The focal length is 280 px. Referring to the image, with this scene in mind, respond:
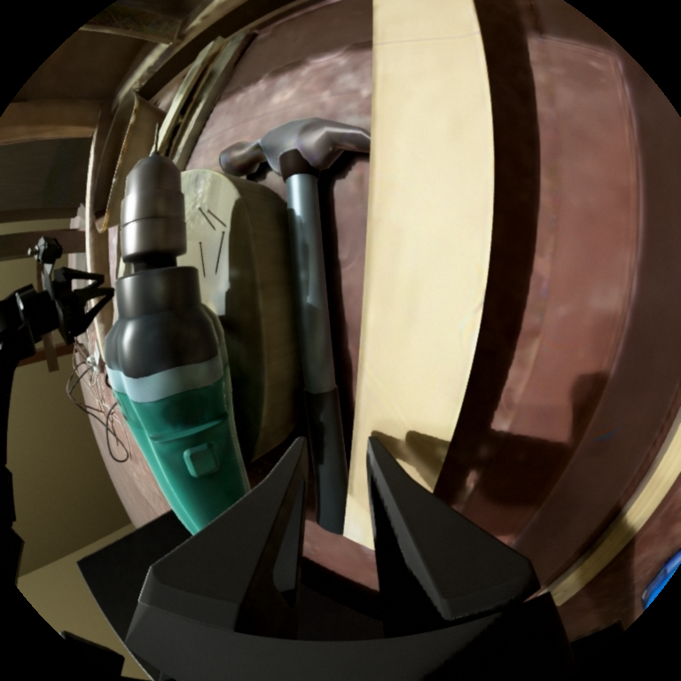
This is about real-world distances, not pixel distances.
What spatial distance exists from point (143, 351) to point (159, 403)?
0.084 ft

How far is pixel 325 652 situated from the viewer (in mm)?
21

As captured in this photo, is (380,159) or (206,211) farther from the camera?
(206,211)

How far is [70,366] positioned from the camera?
1128 millimetres

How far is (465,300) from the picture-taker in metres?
0.093

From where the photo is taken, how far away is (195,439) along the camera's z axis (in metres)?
0.124

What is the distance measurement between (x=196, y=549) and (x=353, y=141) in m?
0.192

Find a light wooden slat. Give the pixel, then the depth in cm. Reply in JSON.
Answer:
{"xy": [181, 99], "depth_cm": 20.3}

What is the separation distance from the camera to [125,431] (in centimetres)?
62.1

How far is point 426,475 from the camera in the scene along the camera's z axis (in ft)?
0.399

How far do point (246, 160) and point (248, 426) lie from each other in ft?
0.684

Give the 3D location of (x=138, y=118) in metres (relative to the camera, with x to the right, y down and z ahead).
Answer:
(-0.258, -0.284, 0.211)

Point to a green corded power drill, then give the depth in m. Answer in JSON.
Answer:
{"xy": [156, 323], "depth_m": 0.107}

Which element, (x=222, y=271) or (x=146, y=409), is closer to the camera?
(x=146, y=409)

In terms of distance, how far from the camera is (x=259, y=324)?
0.163 metres

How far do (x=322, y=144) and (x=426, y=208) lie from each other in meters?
0.105

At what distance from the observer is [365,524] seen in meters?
0.157

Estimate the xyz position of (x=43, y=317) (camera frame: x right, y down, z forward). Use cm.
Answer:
(-36.7, -2.9, 20.4)

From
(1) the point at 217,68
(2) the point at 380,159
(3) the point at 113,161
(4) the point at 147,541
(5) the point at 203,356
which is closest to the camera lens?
(2) the point at 380,159
